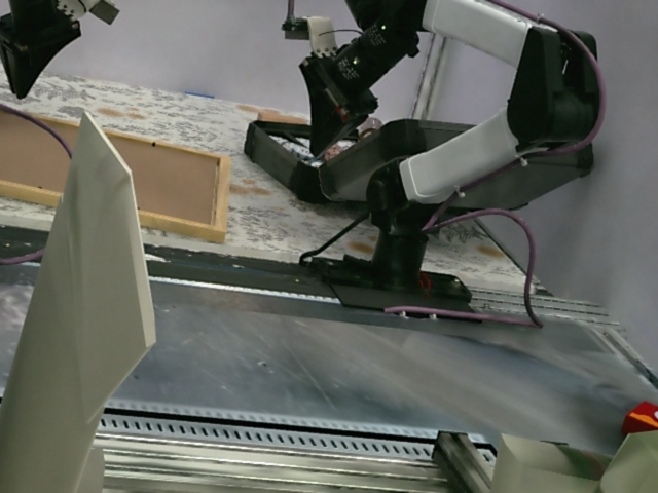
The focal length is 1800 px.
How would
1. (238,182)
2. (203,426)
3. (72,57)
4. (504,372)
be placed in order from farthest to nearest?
(72,57)
(238,182)
(504,372)
(203,426)

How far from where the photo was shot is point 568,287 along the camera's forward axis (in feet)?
8.246

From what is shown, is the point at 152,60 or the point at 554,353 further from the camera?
the point at 152,60

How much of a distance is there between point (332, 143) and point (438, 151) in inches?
7.70

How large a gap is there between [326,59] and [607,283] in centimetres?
49.4

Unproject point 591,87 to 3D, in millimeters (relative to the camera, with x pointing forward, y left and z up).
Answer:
(2023, -296, 179)

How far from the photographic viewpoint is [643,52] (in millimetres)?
2387

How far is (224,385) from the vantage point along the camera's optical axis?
1.822 meters

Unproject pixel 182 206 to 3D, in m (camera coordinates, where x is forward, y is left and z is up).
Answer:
(2.309, 0.188, 0.051)

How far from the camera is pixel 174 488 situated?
1609 mm

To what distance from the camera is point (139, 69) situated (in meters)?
2.876

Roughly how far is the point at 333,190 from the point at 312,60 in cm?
23.7

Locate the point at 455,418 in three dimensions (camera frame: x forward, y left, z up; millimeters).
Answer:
(1883, -133, -181)

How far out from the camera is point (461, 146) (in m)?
2.105

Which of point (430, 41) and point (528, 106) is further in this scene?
point (430, 41)

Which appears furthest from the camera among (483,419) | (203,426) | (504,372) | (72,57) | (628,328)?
(72,57)

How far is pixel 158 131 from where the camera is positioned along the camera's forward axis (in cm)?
265.5

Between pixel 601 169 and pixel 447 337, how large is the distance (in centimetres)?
47.2

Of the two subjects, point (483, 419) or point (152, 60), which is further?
point (152, 60)

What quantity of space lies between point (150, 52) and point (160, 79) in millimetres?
48

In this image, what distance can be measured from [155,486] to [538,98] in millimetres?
660

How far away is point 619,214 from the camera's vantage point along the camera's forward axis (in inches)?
94.24

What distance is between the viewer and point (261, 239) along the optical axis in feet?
7.544
